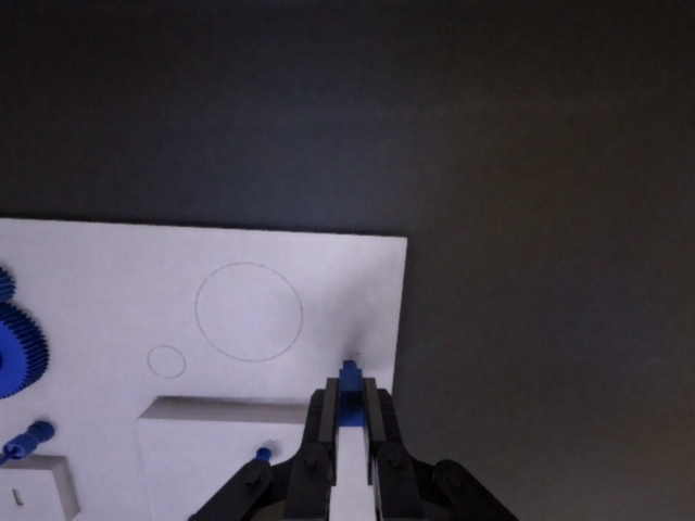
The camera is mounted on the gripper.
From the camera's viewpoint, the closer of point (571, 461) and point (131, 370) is point (131, 370).
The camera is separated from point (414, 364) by 159 mm.
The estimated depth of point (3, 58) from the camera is 114 mm.
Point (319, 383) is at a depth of 154 mm.
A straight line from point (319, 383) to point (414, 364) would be 62 mm long.
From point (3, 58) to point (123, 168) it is 62 mm.
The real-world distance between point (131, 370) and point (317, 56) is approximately 208 mm.
